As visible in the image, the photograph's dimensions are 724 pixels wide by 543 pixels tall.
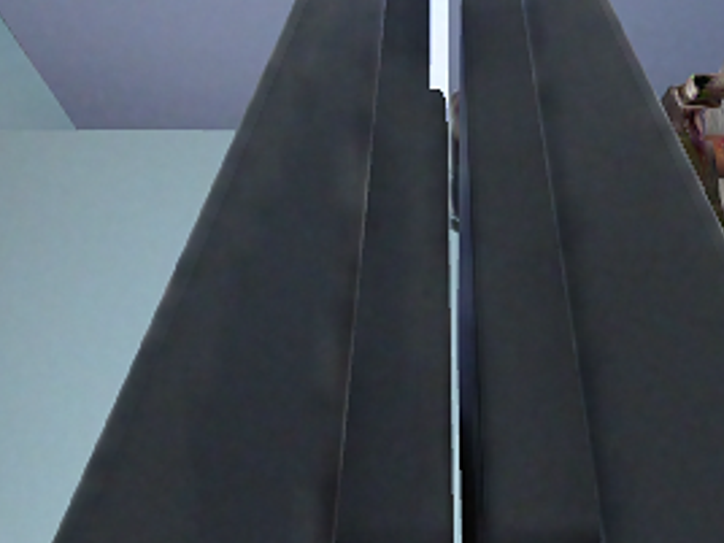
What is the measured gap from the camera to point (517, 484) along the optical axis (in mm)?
37

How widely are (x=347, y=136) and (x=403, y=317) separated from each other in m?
0.01

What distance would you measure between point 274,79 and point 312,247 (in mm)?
14

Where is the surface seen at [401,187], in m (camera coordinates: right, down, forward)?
(0.001, -0.003, 0.051)

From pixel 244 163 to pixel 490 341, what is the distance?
0.01 m

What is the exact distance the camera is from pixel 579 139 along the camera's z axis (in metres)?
0.05

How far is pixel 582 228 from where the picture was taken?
0.05 m

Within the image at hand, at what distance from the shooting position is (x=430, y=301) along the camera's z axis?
0.04 meters

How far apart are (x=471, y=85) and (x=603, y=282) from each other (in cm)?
1.7

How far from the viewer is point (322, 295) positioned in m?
0.04

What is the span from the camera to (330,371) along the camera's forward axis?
0.132 feet

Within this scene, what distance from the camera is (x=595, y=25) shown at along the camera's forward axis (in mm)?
62

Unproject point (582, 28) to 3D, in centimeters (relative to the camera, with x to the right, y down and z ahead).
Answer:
(1.0, -1.1, 6.2)

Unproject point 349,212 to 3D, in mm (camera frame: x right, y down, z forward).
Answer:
(0, -2, 48)

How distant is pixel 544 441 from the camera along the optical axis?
38 millimetres

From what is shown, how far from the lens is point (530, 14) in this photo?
6.4 centimetres
